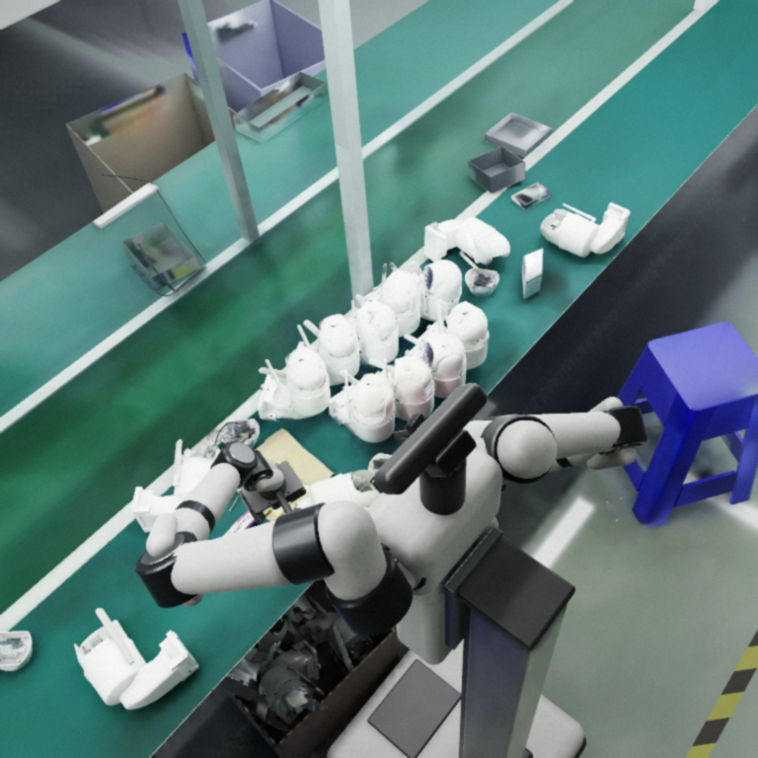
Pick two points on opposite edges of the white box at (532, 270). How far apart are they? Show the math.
Actual span ≈ 11.2 cm
Opposite edges: (532, 252), (532, 295)
Span in the image = 295 − 252 = 43 px
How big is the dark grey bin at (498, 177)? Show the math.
Actual span ≈ 14.9 cm
Opposite edges: (473, 180), (520, 159)
Span in the image = √((520 − 473)² + (180 − 159)²) = 51 px
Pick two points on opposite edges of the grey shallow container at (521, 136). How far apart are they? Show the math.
Actual span ≈ 16.4 cm
Opposite edges: (494, 125), (540, 144)
Span in the image = √((540 − 494)² + (144 − 125)²) = 50 px
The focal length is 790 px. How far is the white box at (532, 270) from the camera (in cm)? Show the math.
Distance = focal length × actual span ÷ span in the image = 790 × 11.2 ÷ 43 = 205.8 cm
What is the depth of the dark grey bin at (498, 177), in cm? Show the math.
Distance = focal length × actual span ÷ span in the image = 790 × 14.9 ÷ 51 = 230.8 cm
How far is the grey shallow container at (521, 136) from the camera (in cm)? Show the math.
Distance = focal length × actual span ÷ span in the image = 790 × 16.4 ÷ 50 = 259.1 cm
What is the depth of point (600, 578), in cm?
235.4
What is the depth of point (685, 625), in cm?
225.0
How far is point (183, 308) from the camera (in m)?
2.118
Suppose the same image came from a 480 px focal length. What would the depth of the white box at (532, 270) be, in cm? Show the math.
Distance = focal length × actual span ÷ span in the image = 480 × 11.2 ÷ 43 = 125.0 cm
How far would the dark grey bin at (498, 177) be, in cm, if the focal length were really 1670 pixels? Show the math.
Distance = focal length × actual span ÷ span in the image = 1670 × 14.9 ÷ 51 = 487.9 cm
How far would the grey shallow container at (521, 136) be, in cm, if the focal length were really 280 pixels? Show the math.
Distance = focal length × actual span ÷ span in the image = 280 × 16.4 ÷ 50 = 91.8 cm
